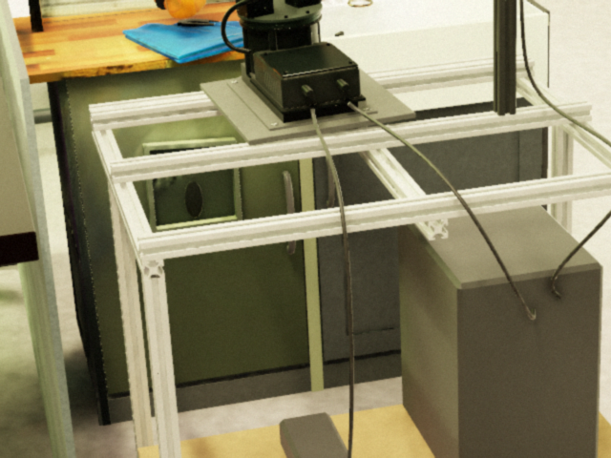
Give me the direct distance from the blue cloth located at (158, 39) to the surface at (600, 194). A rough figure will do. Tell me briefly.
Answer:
Straight line: 74 cm.
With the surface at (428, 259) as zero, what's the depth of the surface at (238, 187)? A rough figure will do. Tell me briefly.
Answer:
Estimated 44 cm.
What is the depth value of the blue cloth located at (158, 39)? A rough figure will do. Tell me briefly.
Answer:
Close to 208 cm.
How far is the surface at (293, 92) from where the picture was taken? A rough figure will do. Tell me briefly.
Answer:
170 cm from the camera.
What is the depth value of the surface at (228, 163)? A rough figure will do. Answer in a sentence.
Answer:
The surface at (228, 163) sits about 168 cm away.
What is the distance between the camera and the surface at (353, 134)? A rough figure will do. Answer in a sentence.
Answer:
Its depth is about 171 cm.
